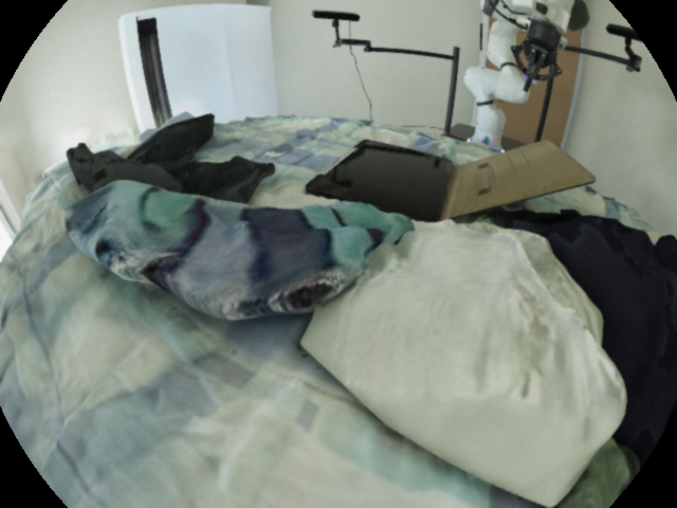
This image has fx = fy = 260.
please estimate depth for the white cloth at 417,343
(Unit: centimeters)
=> 14.3
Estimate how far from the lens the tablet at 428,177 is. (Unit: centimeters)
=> 45.7
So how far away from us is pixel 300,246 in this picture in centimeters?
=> 20.9
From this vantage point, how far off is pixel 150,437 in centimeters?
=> 9.8
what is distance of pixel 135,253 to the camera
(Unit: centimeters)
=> 17.3
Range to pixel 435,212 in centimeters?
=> 37.2
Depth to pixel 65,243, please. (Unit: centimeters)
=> 20.5
